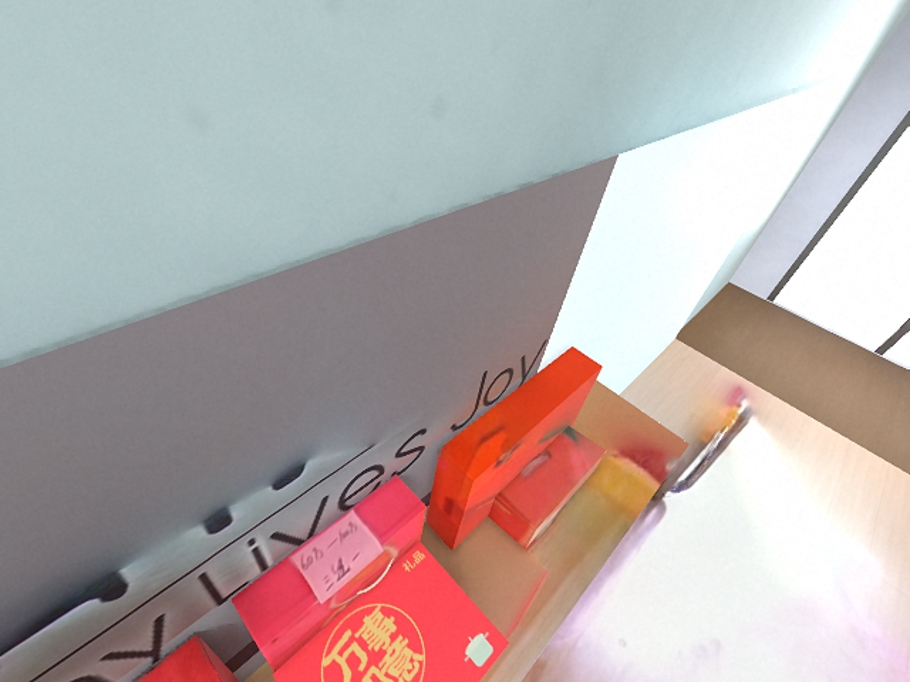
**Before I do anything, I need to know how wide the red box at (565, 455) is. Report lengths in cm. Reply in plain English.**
Probably around 14.1 cm.

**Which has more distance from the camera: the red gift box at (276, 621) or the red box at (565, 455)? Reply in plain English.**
The red box, by depth.

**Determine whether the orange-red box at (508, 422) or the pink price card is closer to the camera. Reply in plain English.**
Closer: the pink price card

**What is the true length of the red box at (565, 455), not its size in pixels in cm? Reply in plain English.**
Looks like 35.8 cm.

